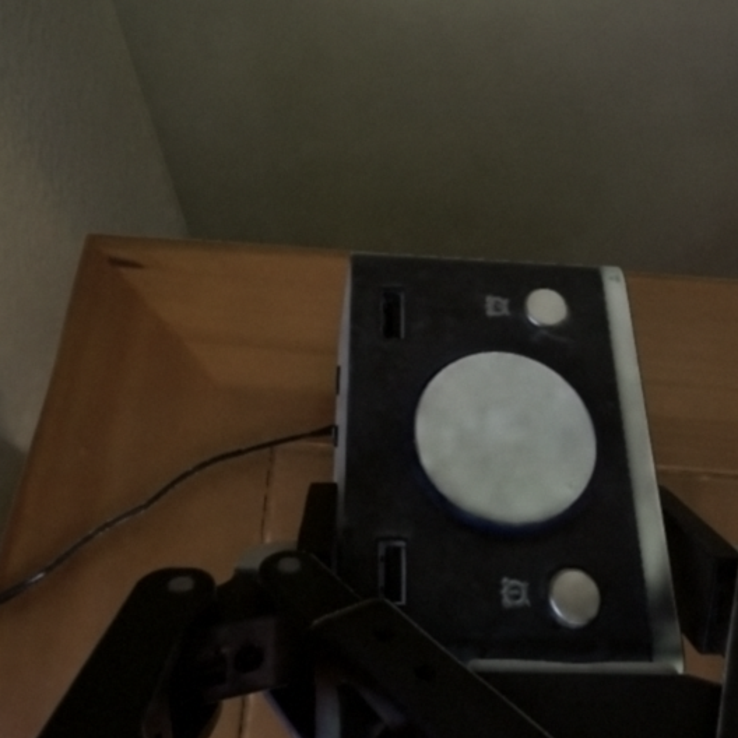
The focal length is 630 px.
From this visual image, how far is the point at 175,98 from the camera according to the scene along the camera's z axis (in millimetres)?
502

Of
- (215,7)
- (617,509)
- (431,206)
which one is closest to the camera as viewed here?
(617,509)

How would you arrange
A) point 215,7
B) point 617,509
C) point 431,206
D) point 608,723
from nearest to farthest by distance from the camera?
1. point 608,723
2. point 617,509
3. point 215,7
4. point 431,206

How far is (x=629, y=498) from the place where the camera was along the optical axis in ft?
0.444

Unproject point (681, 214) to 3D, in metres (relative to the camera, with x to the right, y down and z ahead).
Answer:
(0.295, -0.146, 0.603)

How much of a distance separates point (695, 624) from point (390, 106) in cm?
45.8

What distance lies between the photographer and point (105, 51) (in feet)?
1.388

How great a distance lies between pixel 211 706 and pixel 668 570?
0.306 feet

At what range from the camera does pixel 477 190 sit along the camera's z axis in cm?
58.6

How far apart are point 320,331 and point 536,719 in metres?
0.166

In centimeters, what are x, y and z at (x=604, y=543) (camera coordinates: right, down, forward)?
(4.9, 3.6, 13.1)

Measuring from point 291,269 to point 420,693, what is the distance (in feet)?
0.615

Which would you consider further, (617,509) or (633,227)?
(633,227)

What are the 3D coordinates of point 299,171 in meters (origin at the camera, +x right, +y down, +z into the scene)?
(-0.064, -0.181, 0.573)

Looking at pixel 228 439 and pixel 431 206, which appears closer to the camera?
pixel 228 439

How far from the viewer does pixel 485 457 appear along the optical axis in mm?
132

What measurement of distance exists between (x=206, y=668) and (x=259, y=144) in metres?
0.509

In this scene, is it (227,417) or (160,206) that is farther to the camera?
(160,206)

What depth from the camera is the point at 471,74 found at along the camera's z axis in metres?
0.471

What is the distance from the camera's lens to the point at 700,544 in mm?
127

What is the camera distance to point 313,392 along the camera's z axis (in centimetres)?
22.2

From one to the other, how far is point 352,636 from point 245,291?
0.560ft

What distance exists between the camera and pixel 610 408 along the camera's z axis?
14.3 centimetres
